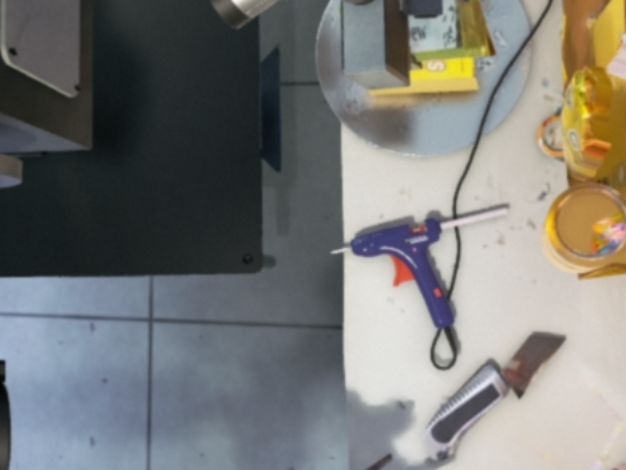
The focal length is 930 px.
Q: Measure how far the silver utility knife seen at (x=442, y=430) and the spot at pixel (x=54, y=3) are from each other.
A. 31.4 cm
B. 63.0 cm
A: B
Q: what is distance between the spot at pixel (x=114, y=66) and the blue hot glue gun seen at (x=383, y=241)
A. 45.9 cm
B. 20.0 cm
C. 30.3 cm
A: A
Q: At what distance from the camera does the spot at pixel (x=221, y=235) appear?
A. 65.1 cm
B. 121.8 cm
A: B
Q: Can you tell if the spot at pixel (x=615, y=235) is more than 150 cm away from the camera?
A. Yes
B. No
A: B
